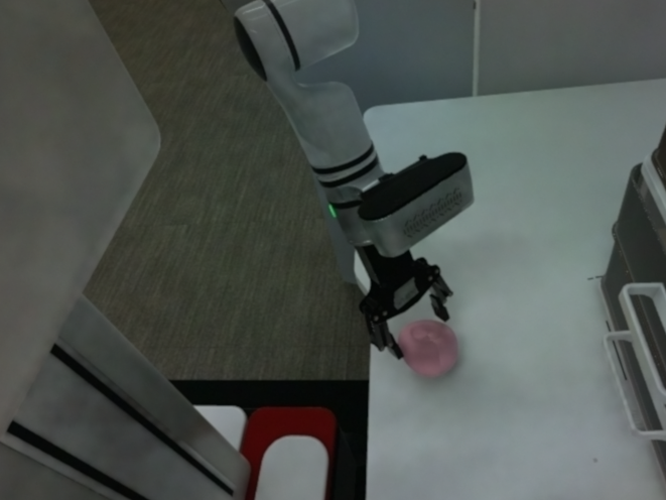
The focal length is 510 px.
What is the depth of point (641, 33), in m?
0.816
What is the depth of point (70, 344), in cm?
52.1
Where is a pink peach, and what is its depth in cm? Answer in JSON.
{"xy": [424, 351], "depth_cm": 52.7}
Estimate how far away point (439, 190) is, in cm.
37.3
